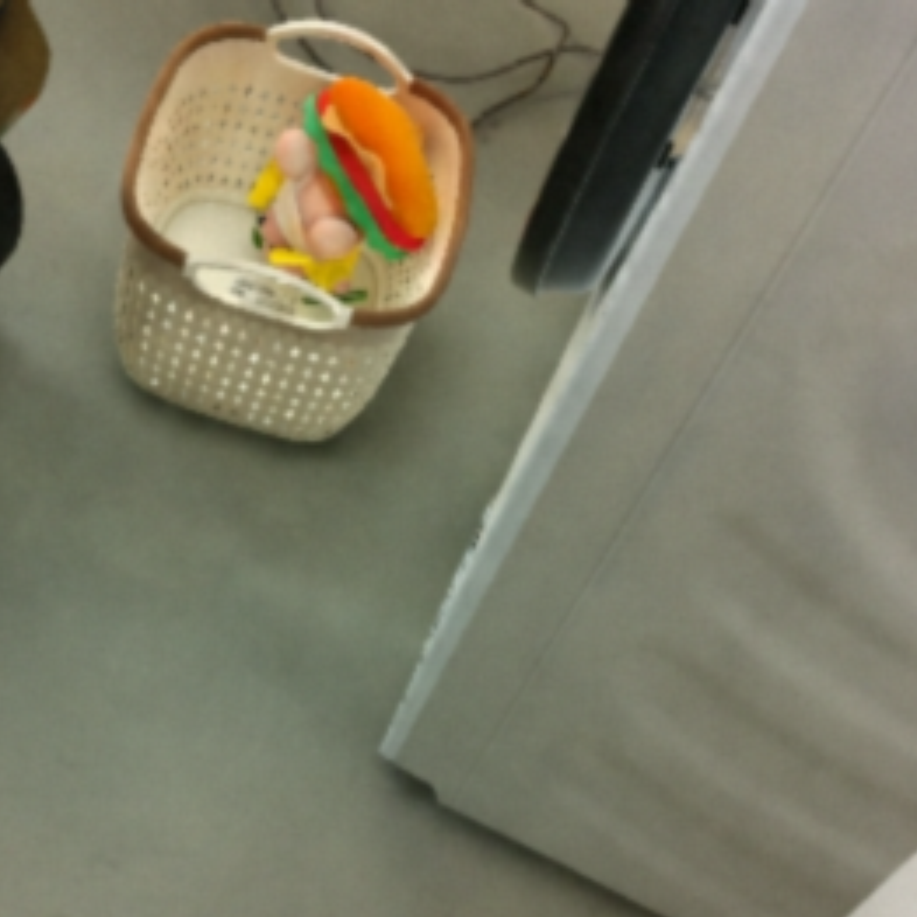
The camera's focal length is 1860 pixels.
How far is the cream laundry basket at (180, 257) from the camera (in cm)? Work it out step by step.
Real size ≈ 23.1 cm
Edges: (122, 169), (450, 278)
Apparent size = sqrt((450 - 122)^2 + (278 - 169)^2) = 346 px
Distance from the camera = focal length * real size / apparent size = 1860 * 23.1 / 346 = 124.2 cm
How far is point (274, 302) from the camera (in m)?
1.41
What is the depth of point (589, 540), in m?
0.96
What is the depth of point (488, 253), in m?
1.53
